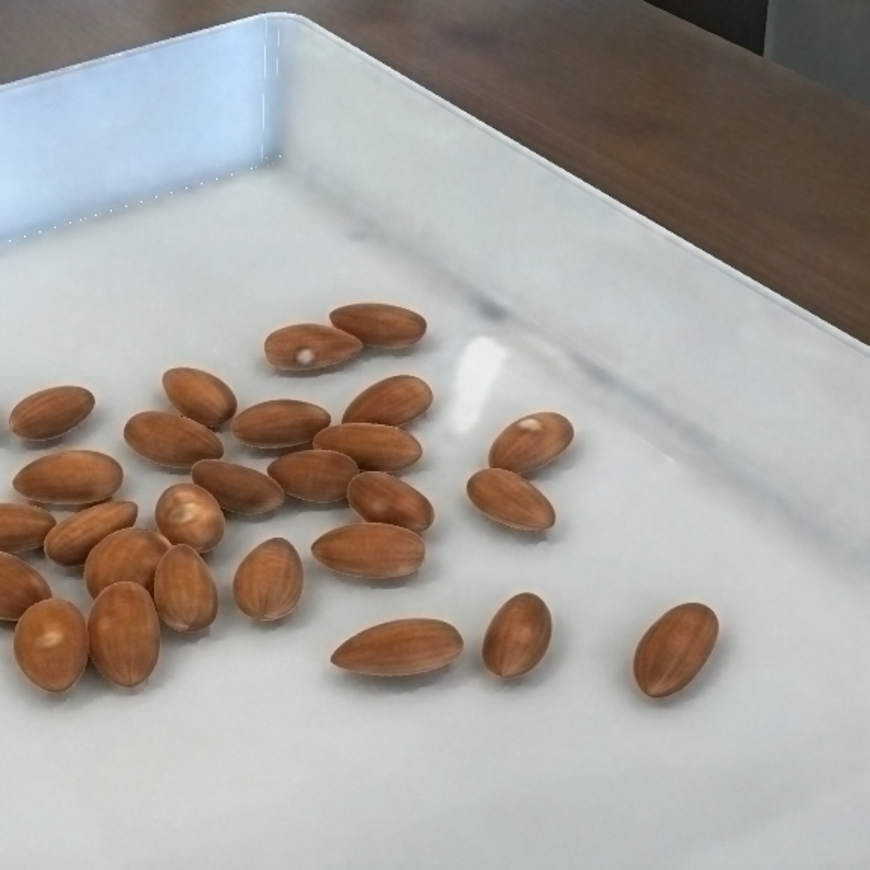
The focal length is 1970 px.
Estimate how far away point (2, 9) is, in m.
0.593
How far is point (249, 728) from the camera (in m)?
0.319
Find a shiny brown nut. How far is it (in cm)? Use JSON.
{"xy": [178, 508], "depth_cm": 35.8}
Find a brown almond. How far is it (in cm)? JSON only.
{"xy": [372, 645], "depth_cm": 32.4}
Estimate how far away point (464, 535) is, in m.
0.359
